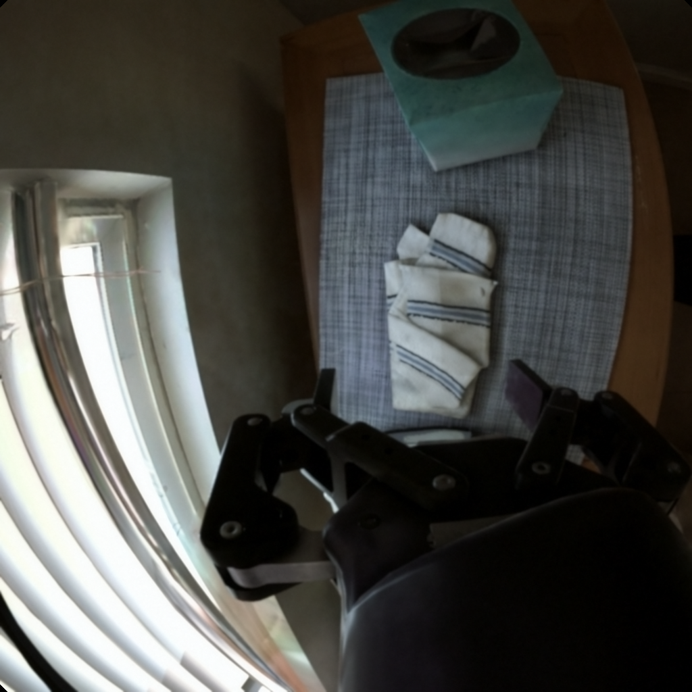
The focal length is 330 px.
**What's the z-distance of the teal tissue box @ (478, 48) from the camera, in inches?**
6.1 in

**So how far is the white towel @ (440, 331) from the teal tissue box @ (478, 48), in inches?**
10.1 in

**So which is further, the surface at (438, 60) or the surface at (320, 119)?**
The surface at (320, 119)

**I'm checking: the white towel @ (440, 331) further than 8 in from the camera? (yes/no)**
Yes

